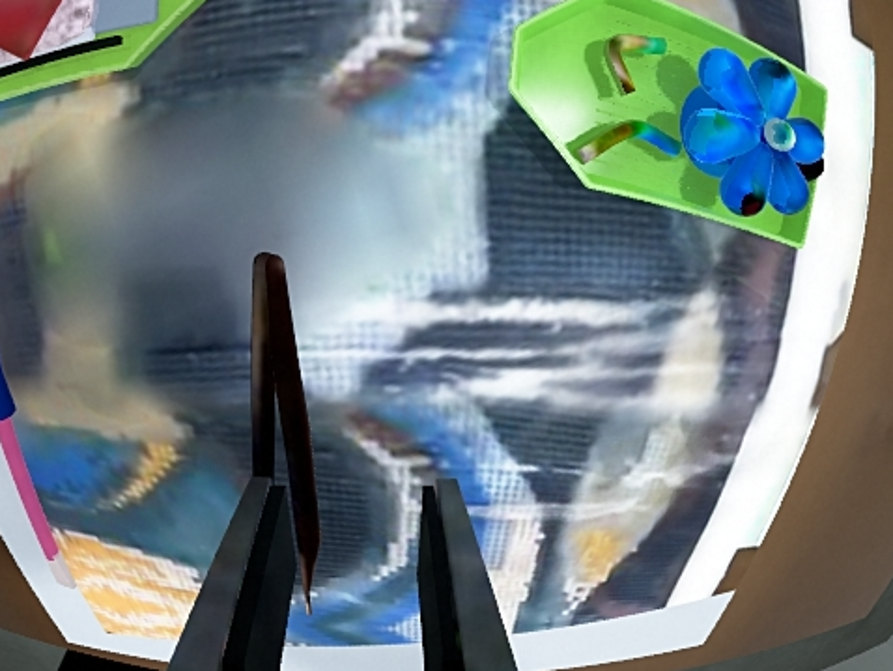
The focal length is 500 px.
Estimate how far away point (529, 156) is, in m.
0.099
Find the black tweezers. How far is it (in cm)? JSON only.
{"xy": [277, 376], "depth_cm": 12.0}
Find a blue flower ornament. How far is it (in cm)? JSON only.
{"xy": [742, 142], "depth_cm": 7.5}
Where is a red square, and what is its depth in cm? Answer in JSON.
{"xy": [23, 19], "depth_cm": 6.8}
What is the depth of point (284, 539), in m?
0.090
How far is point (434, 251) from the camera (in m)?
0.110
